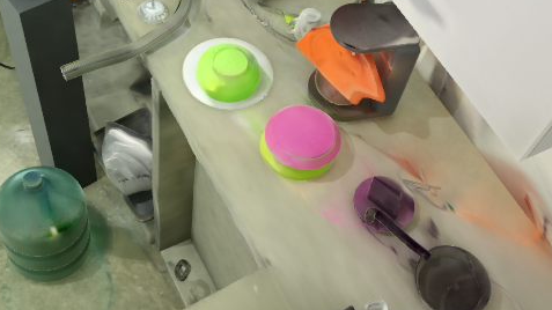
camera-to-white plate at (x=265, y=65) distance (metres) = 1.9
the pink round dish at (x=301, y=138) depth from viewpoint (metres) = 1.7
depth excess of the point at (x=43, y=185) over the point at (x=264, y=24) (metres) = 0.3
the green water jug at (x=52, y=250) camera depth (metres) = 2.3
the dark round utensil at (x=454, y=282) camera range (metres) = 1.6
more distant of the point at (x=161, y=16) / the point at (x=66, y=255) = point at (x=66, y=255)
